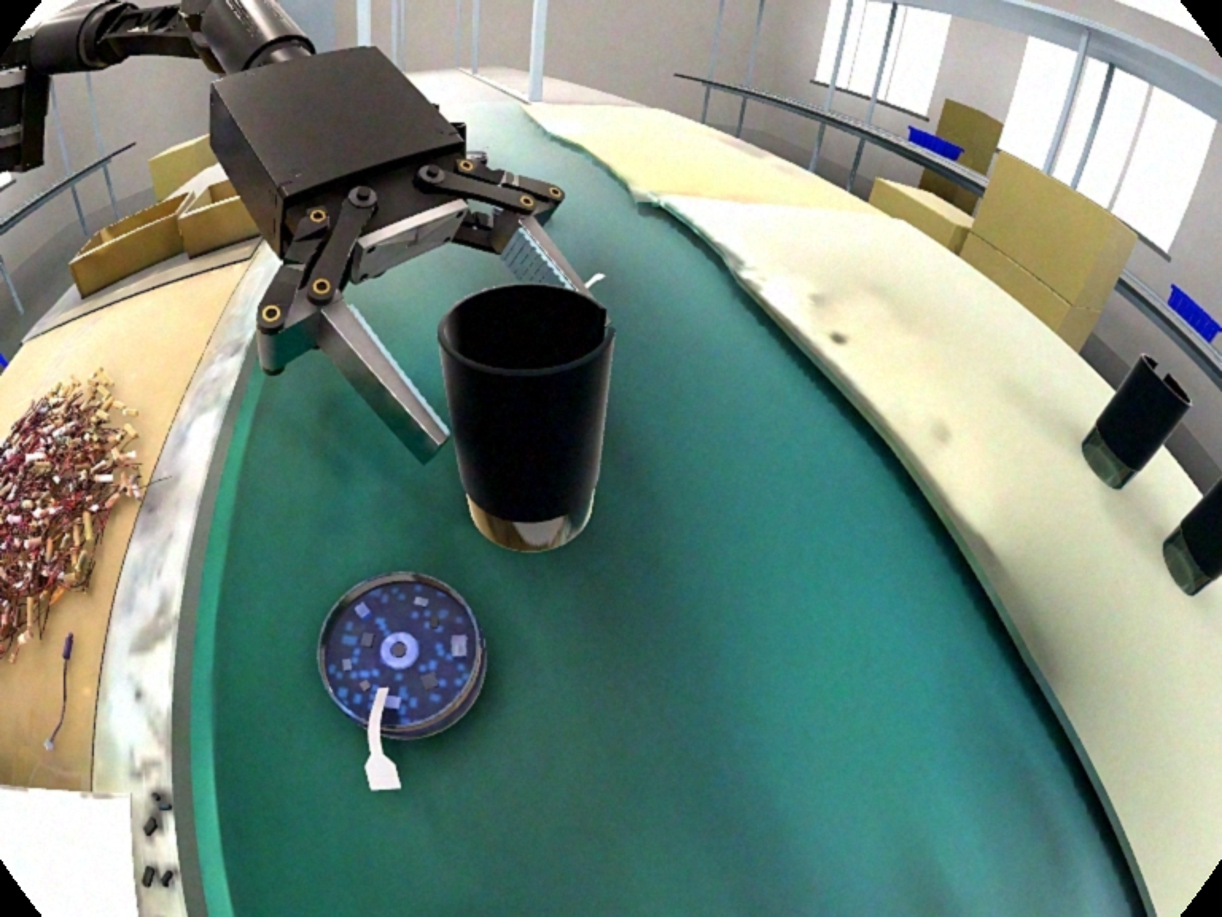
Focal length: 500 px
Prompt: What is the real-world size of the black cylinder at pixel x=511, y=470 at its longest (millimeters)?
Response: 112 mm

Prompt: How much jaw opening does the black cylinder at pixel x=511, y=470 require (millimeters)?
Response: 56 mm

Prompt: Say the depth of the black cylinder at pixel x=511, y=470. Measure in millimeters.
Response: 177 mm

Prompt: Judging from the image, how far is the black cylinder at pixel x=511, y=470 from the brown box at pixel x=110, y=244 (millimeters)?
Response: 613 mm

